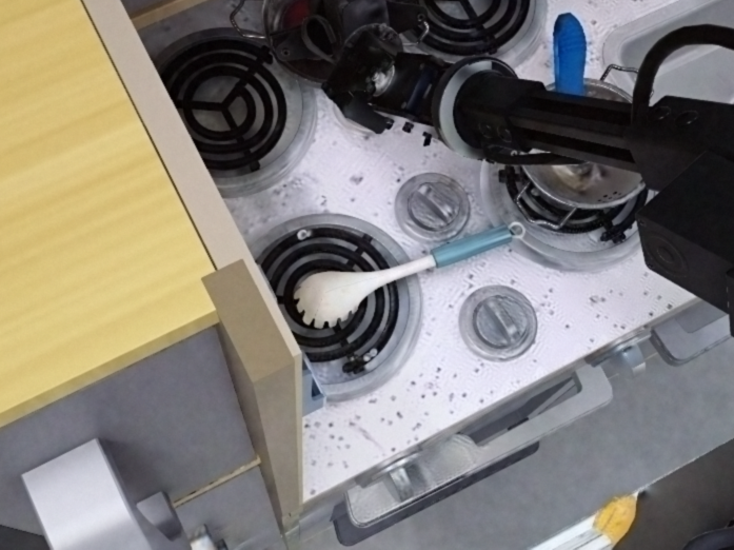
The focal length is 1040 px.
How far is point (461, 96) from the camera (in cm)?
49.4
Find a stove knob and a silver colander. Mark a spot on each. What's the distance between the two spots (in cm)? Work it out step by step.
Stove knob: at (424, 201), depth ≈ 73.2 cm
Silver colander: at (563, 184), depth ≈ 72.6 cm
Offset across the image ≈ 9.8 cm
Depth offset = 73.2 − 72.6 = 0.6 cm
Total distance = √(offset across the image² + depth offset²) = √(9.8² + 0.6²) = 9.8 cm
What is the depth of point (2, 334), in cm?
24.8
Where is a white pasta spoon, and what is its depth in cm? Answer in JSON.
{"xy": [317, 297], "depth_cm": 68.1}
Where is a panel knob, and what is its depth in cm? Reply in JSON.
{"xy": [397, 478], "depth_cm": 72.1}
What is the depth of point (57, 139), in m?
0.265
